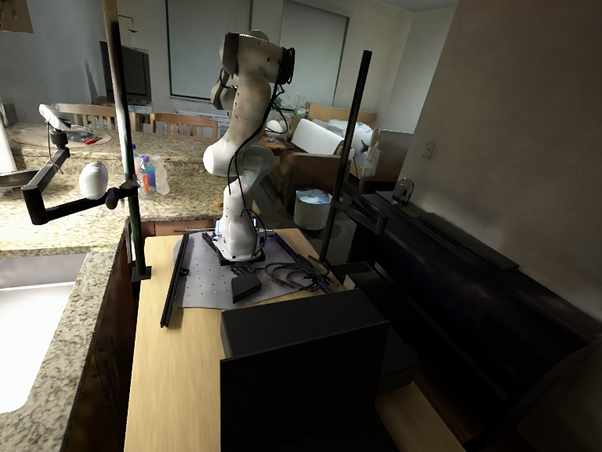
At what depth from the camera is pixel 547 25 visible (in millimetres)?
1404

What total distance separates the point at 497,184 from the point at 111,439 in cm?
210.8

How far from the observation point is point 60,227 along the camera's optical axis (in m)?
1.051

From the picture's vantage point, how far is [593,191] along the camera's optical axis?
1.281 metres

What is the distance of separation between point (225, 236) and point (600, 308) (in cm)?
166.8

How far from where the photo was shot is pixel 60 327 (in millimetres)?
706

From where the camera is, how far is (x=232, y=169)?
981mm

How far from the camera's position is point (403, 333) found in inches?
64.05

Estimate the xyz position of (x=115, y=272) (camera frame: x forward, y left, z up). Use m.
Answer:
(1.064, 0.688, -0.173)

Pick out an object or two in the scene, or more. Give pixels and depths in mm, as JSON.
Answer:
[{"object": "round placemat", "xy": [30, 134], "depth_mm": 1496}, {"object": "black box", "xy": [248, 283], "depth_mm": 967}, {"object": "wooden chair", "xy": [174, 116], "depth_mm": 2103}]

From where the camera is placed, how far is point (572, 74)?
4.353ft

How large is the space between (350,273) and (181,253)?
108.8 cm

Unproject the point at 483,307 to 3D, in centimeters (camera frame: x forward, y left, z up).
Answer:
(133.3, -84.7, -37.7)

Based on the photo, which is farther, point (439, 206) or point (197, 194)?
point (439, 206)

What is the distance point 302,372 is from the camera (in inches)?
21.96

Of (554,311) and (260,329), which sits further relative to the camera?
(554,311)

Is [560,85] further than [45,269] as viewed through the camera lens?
Yes

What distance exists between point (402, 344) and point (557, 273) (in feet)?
3.867
